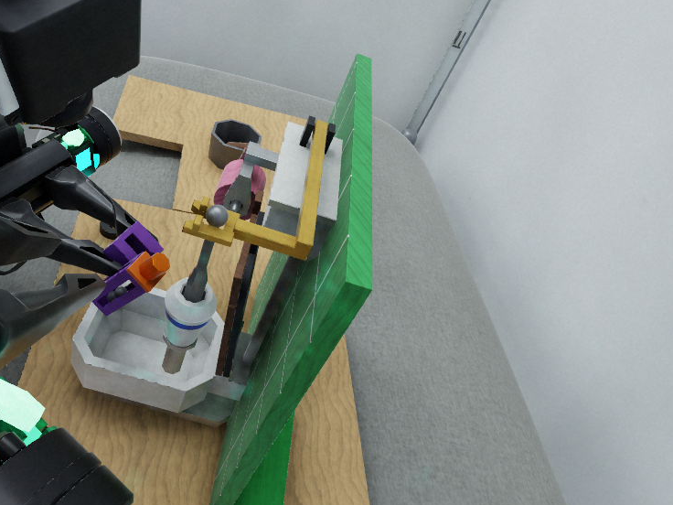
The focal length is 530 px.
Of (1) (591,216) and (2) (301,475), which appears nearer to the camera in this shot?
(2) (301,475)

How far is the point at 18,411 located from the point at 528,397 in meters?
0.73

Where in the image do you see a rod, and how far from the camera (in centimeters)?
(193, 284), 20.8 centimeters

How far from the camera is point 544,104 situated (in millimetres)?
809

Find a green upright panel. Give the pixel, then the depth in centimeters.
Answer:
(259, 392), 28.4 centimeters

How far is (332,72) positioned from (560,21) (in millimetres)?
401

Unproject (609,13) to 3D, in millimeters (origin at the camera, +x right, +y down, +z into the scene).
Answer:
(356, -316, 719)

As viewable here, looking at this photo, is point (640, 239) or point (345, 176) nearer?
point (345, 176)

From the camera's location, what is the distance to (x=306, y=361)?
21.3 cm

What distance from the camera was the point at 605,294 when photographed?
65.5 cm

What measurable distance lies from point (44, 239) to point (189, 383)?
16.4 centimetres

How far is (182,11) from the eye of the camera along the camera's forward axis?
35.37 inches

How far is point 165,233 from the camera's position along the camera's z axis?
0.48m

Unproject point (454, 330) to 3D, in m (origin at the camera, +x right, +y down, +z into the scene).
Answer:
(0.123, 0.081, 0.578)

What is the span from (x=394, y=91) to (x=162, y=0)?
47.1 centimetres

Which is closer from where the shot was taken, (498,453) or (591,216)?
(498,453)

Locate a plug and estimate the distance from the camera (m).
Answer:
(143,273), 0.260 m

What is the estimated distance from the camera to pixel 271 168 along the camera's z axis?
0.35 m

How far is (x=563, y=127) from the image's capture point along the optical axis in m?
0.76

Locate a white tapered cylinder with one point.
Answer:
(177, 321)

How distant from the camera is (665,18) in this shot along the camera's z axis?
2.094 ft
